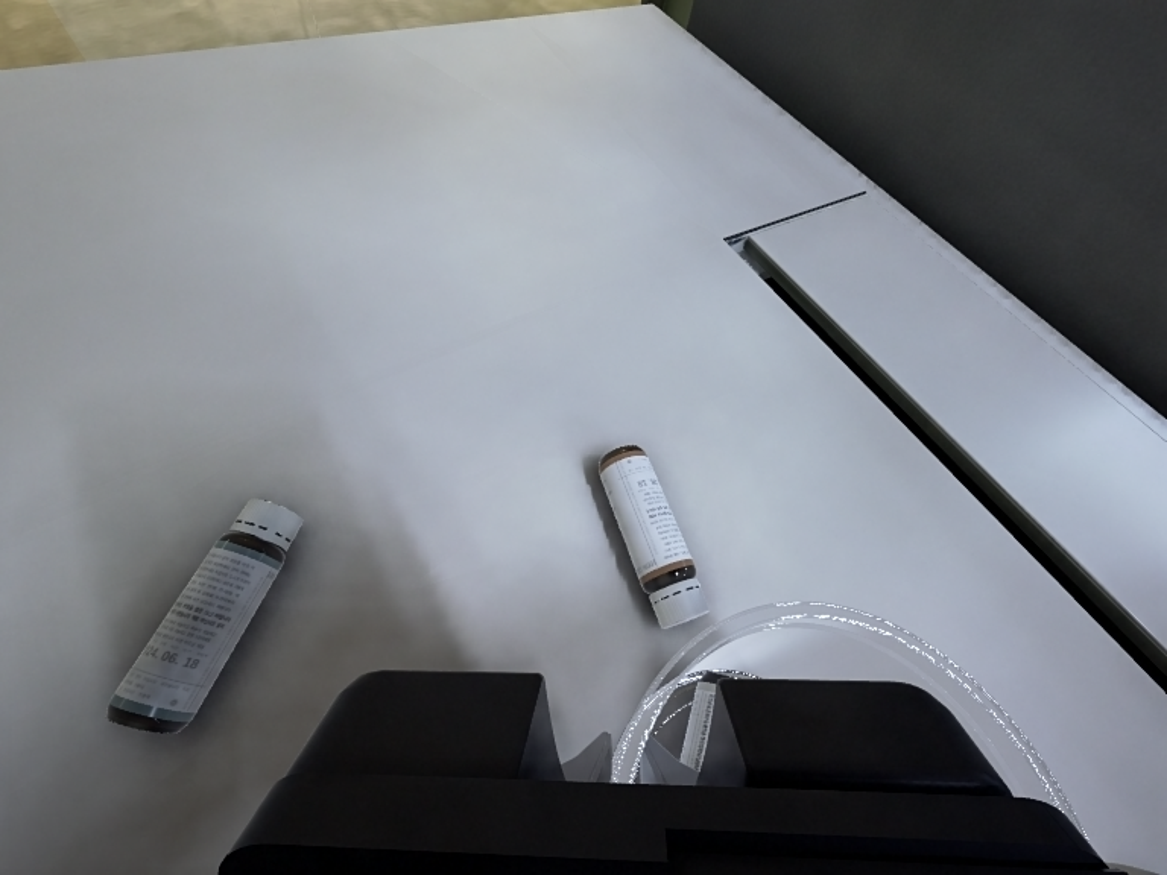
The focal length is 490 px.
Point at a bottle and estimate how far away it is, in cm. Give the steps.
Position in the image: (195, 650)
Edge pixels: (167, 616), (229, 657)
Apparent size = sqrt((229 - 167)**2 + (657 - 616)**2) = 74 px
Physical size ~ 2.4 cm
Depth = focal length * physical size / apparent size = 490 * 2.4 / 74 = 15.9 cm
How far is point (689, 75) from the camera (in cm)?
45.9
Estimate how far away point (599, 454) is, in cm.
24.8
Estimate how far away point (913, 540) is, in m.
0.247
